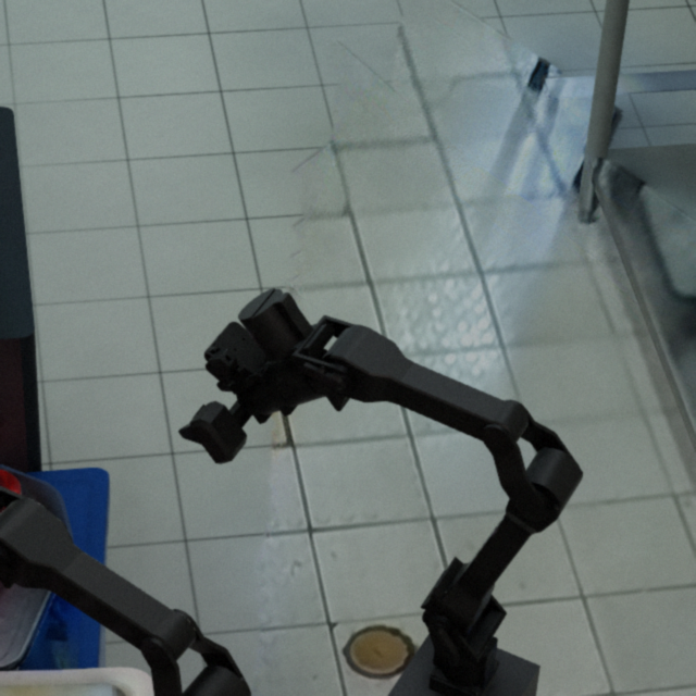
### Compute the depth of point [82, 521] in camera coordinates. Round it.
3.3 meters.

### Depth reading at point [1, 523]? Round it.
2.4 meters.

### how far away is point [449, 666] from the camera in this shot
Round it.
2.9 meters.

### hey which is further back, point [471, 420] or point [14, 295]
Point [14, 295].

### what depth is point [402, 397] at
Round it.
2.6 meters.

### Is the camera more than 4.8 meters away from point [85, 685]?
No.

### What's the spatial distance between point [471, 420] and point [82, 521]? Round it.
0.8 meters.

